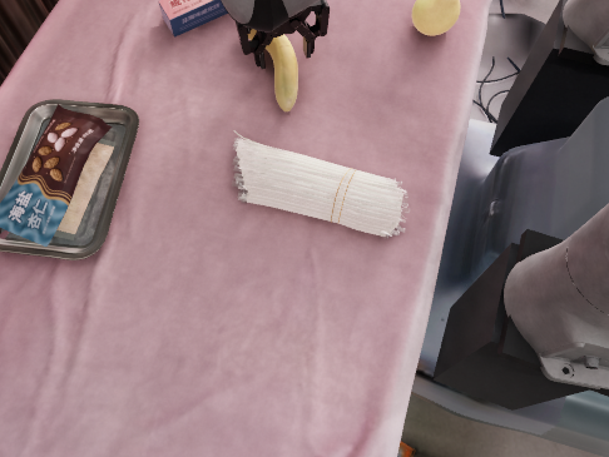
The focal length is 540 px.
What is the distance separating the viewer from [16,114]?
2.699 feet

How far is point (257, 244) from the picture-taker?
29.11 inches

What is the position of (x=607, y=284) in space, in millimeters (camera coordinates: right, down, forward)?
(275, 50, 517)

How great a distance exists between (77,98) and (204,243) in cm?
34.1

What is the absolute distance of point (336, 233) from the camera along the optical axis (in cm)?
74.6

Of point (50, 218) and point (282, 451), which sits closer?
point (282, 451)

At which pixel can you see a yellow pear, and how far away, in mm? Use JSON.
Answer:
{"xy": [435, 18], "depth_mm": 833}

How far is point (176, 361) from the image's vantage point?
2.221 ft

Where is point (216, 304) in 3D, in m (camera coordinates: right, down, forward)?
(-0.117, 0.099, 0.707)

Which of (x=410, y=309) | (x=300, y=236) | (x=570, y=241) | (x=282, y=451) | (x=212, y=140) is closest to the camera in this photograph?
(x=570, y=241)

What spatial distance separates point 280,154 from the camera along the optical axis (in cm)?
74.0

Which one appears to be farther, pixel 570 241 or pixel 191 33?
pixel 191 33

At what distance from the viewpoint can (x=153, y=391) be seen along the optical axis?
2.179 ft

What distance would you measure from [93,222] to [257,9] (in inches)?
15.63

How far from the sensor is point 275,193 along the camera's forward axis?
2.363ft

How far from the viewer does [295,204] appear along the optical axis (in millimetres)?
721

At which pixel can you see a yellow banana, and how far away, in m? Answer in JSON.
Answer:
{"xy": [285, 56], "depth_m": 0.824}

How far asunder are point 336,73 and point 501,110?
0.52 meters

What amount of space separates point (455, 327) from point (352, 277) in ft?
1.02
